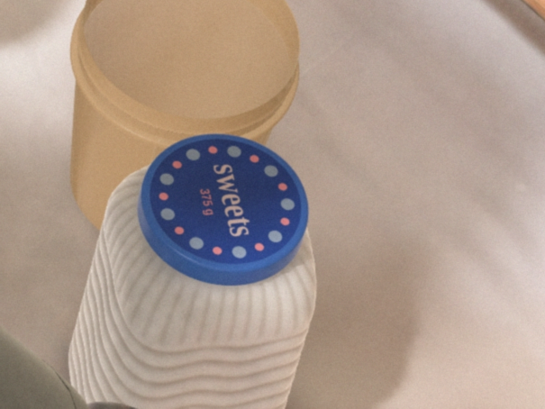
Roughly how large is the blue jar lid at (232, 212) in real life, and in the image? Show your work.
Physical size ≈ 8.7 cm
Endpoints: (142, 182), (304, 236)
Size in the image = √((304 − 142)² + (236 − 182)²) = 171 px
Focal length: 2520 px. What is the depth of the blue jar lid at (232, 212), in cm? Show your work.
Distance = focal length × physical size ÷ size in the image = 2520 × 8.7 ÷ 171 = 128.2 cm
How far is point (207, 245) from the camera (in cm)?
127.5
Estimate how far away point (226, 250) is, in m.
1.276
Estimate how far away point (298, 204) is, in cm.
130.2
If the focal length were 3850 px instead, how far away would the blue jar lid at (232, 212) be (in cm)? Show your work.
Distance = focal length × physical size ÷ size in the image = 3850 × 8.7 ÷ 171 = 195.9 cm
